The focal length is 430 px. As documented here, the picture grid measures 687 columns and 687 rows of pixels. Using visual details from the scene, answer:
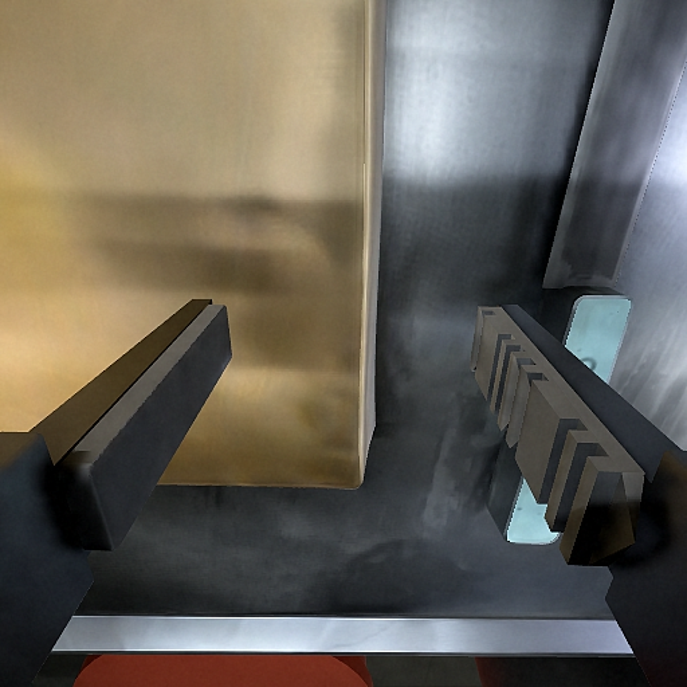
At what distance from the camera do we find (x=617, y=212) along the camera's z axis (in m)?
0.143

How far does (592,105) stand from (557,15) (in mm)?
28

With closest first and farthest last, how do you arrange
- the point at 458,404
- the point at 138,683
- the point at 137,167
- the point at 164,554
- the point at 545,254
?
the point at 137,167 < the point at 545,254 < the point at 458,404 < the point at 164,554 < the point at 138,683

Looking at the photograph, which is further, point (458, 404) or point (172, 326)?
point (458, 404)

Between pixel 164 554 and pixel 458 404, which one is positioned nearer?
pixel 458 404

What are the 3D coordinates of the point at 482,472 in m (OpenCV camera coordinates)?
(0.068, 0.063, 0.210)

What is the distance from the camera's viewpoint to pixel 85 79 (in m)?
0.086

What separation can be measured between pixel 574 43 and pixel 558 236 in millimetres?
57

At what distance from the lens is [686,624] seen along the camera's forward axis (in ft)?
0.106

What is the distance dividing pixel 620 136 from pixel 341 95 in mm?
97

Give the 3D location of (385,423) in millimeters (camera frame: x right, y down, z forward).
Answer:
(19, 36, 194)

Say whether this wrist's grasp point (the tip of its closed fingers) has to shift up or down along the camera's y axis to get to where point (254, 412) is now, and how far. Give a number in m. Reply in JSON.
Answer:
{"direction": "down", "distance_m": 0.023}

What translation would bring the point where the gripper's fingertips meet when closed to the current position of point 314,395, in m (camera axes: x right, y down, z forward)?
(-0.010, 0.017, 0.049)

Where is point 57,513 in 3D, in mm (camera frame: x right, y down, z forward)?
(-26, 15, 38)

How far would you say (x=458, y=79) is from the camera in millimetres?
133

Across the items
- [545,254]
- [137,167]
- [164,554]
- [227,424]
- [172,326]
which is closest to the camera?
[172,326]

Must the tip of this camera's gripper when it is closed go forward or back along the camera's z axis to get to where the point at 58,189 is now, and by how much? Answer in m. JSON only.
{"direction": "forward", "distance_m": 0.017}

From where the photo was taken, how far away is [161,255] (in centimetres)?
10.5

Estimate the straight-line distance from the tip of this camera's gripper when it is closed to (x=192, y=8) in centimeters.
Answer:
6.9

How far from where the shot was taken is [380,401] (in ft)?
0.619

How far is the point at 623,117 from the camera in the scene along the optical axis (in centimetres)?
13.0

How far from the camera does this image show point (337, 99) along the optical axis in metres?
0.089

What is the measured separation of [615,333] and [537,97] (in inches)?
3.32

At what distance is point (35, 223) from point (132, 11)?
0.168 feet

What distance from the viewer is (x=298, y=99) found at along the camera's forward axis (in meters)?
0.089
